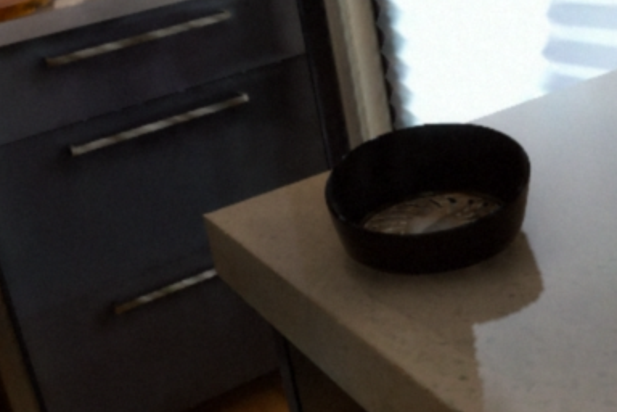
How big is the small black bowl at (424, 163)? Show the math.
Real size ≈ 8.7 cm
Opposite edges: (324, 198), (527, 198)
Size in the image = 527 - 324 = 203 px
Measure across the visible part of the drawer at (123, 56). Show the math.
Real size ≈ 15.7 cm
Opposite edges: (112, 17), (137, 104)
Size in the image = √((137 - 112)² + (104 - 17)²) = 91 px
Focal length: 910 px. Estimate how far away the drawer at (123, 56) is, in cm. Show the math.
Distance = focal length × real size / size in the image = 910 × 15.7 / 91 = 157.0 cm
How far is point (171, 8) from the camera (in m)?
1.602
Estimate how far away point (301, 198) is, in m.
0.477
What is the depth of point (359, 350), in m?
0.339
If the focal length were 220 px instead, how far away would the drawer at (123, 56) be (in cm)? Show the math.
Distance = focal length × real size / size in the image = 220 × 15.7 / 91 = 38.0 cm
